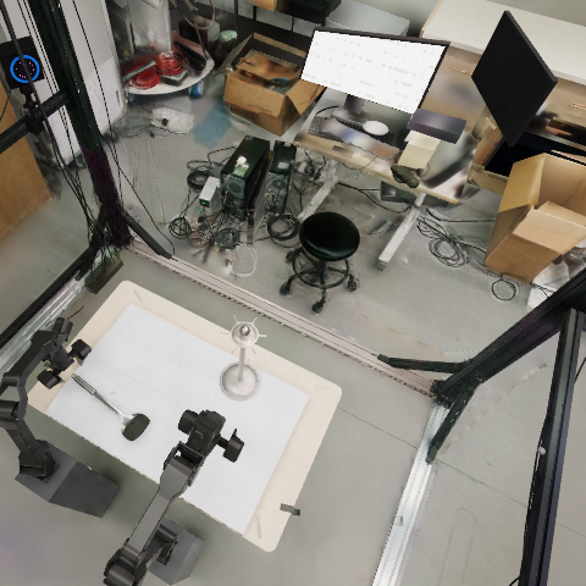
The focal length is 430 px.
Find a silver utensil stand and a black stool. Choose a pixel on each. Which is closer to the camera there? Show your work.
Silver utensil stand: pixel (233, 381), depth ≈ 155.5 cm
Black stool: pixel (337, 230), depth ≈ 223.2 cm
Comparison: 155.5 < 223.2
Answer: silver utensil stand
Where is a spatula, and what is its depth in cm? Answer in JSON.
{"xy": [130, 426], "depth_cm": 147.1}
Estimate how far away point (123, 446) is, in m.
1.445
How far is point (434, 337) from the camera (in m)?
2.418
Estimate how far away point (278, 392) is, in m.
1.559
